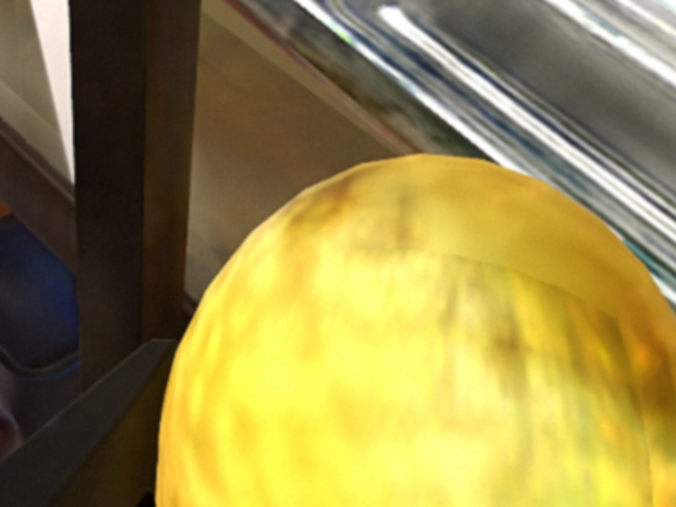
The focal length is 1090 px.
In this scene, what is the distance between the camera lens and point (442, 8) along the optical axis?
33.0 centimetres

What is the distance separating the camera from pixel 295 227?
0.098 metres

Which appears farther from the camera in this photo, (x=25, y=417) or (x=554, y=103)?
(x=25, y=417)

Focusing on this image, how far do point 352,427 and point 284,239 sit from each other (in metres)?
0.020

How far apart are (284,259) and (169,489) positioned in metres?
0.023

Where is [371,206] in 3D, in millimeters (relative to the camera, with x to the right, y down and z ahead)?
(3, -4, 96)

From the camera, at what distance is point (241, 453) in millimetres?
90

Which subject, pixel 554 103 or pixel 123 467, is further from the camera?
pixel 554 103

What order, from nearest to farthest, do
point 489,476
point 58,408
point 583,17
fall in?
point 489,476, point 583,17, point 58,408

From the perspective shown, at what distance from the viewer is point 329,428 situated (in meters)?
0.087

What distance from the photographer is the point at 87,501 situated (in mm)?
86

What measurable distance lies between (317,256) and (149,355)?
0.072 feet

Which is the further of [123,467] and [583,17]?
[583,17]

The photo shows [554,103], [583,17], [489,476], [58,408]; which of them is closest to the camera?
[489,476]

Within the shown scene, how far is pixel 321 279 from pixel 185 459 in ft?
0.065

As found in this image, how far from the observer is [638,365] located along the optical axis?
0.091m

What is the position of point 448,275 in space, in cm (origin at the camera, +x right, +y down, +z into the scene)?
(0.9, 0.2, 8.9)

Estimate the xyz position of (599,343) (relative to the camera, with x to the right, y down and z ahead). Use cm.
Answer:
(2.2, 0.8, 9.0)

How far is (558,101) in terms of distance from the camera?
0.303 meters

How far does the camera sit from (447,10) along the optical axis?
0.330m

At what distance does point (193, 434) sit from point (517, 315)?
0.030 meters

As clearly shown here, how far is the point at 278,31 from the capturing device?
246mm
